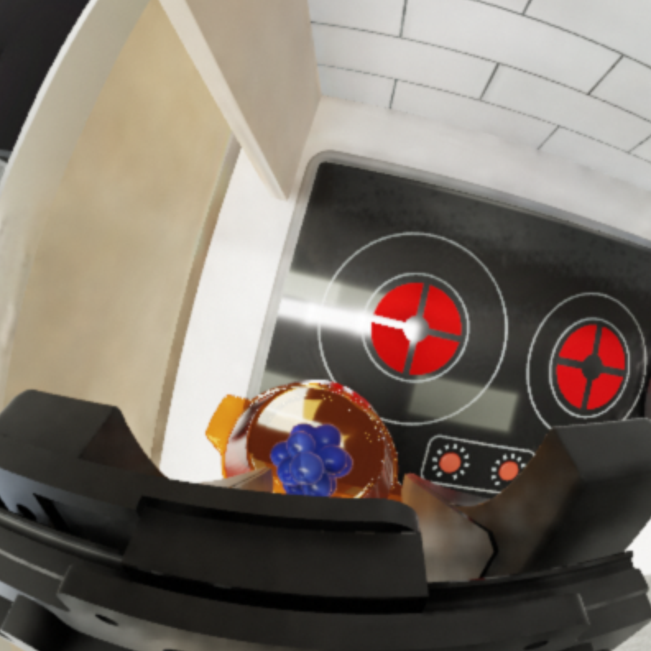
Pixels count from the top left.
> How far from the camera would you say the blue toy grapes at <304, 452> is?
About 20.4 centimetres
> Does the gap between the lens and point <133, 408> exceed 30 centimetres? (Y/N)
N
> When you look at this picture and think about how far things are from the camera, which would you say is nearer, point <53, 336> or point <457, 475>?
Point <53, 336>
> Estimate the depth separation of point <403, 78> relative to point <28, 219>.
About 8.5 centimetres
